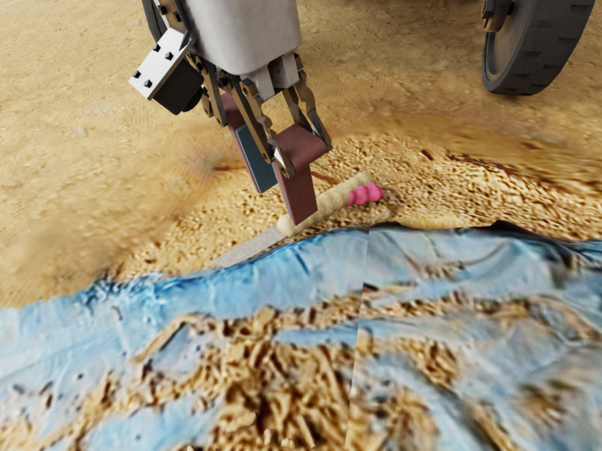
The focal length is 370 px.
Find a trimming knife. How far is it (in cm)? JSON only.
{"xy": [363, 191], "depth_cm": 32.0}
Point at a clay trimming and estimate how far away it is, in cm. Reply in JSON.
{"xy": [247, 417], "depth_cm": 21.2}
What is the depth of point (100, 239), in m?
0.305
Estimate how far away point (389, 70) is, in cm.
48.7
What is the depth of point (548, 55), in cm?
33.5
